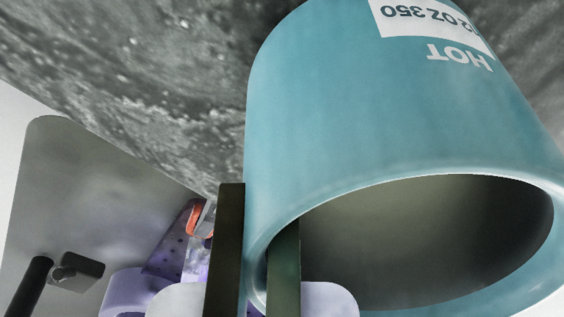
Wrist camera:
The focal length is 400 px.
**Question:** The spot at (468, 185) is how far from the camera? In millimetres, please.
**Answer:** 132

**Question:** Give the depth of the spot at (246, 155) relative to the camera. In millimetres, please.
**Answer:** 109

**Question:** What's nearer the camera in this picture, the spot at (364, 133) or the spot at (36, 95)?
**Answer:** spot at (364, 133)

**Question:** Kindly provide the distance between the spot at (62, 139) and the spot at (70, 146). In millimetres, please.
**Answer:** 10

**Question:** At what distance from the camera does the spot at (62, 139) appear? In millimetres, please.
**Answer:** 355

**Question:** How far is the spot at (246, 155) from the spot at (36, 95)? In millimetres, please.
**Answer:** 111

